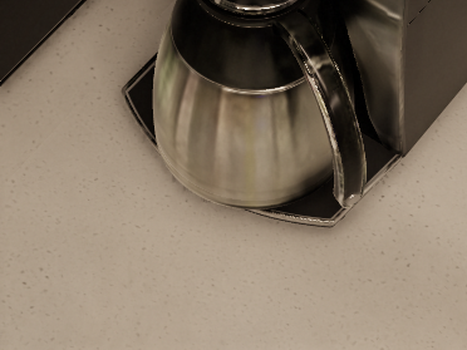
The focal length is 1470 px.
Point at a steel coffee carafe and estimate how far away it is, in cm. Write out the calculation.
Position in the image: (255, 118)
Edges: (153, 83), (352, 81)
Size in the image = sqrt((352 - 153)^2 + (83 - 81)^2) = 199 px
True size ≈ 14.4 cm
Depth = focal length * true size / size in the image = 1470 * 14.4 / 199 = 106.4 cm
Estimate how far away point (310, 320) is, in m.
1.068
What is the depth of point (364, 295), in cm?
108.3
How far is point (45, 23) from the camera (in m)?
1.159
